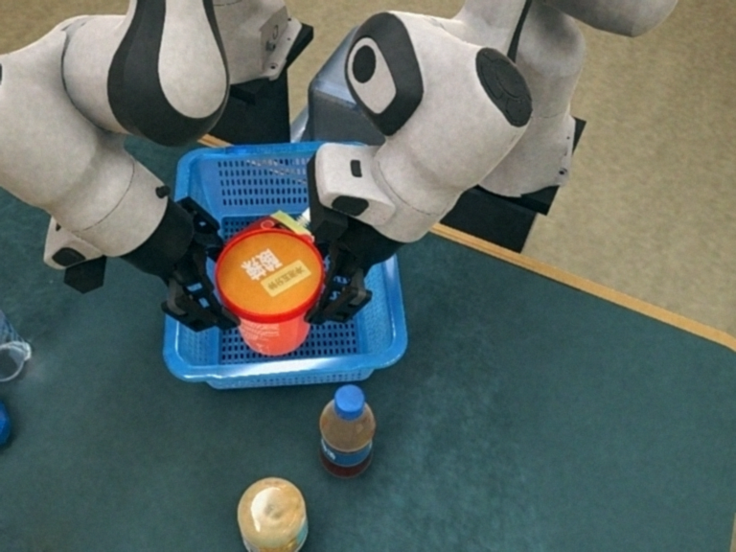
- How far is the bottle at (x=354, y=441) from where the picture was taken?
- approx. 0.705 m
- I want the one farther from the camera, the jar at (x=284, y=524) or the spot at (x=309, y=93).
- the spot at (x=309, y=93)
- Am I right that the spot at (x=187, y=23) is closer to the camera than the spot at (x=250, y=51), or not? True or false?
- true
